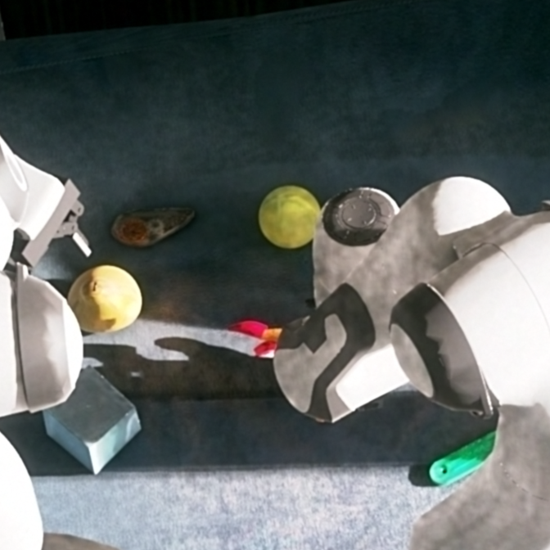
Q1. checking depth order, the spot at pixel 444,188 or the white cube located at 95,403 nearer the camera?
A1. spot at pixel 444,188

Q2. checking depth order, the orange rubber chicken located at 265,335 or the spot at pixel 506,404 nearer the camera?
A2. spot at pixel 506,404

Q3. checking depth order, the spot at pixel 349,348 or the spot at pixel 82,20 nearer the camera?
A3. spot at pixel 349,348

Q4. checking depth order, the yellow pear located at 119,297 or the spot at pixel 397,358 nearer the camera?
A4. spot at pixel 397,358

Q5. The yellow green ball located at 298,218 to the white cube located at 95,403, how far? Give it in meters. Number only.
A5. 0.30

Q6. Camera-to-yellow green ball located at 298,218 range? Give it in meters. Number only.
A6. 3.24

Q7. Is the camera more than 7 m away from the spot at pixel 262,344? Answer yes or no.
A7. no

